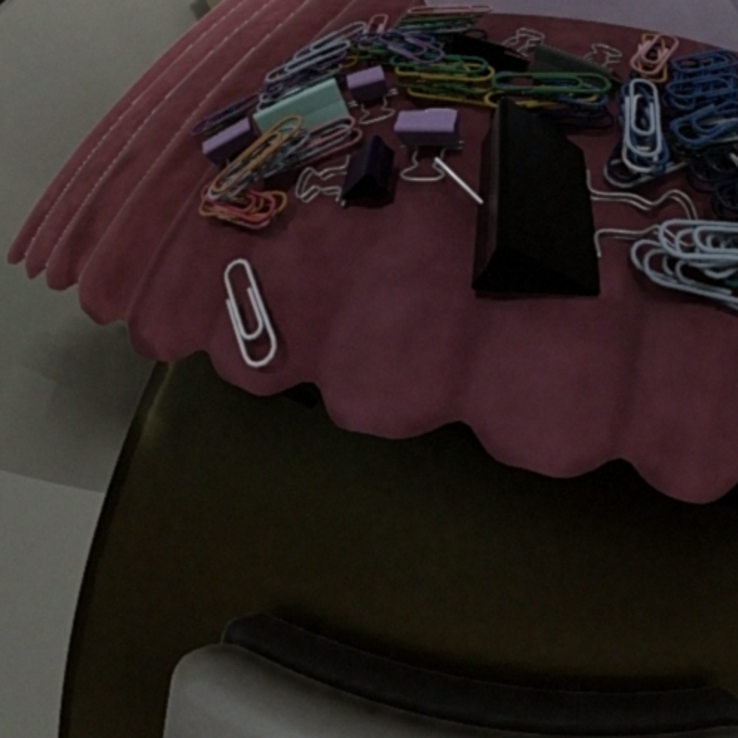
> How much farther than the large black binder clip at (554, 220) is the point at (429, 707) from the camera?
~192 mm.
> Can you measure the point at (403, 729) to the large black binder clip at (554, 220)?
~315 mm.
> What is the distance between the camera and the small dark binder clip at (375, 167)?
~83 mm.
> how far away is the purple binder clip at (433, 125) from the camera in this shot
~80 mm.
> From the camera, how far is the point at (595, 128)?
~77 mm.
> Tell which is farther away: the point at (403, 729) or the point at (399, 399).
The point at (403, 729).
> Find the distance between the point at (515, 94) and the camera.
~82 mm.
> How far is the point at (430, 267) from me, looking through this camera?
~81 mm.
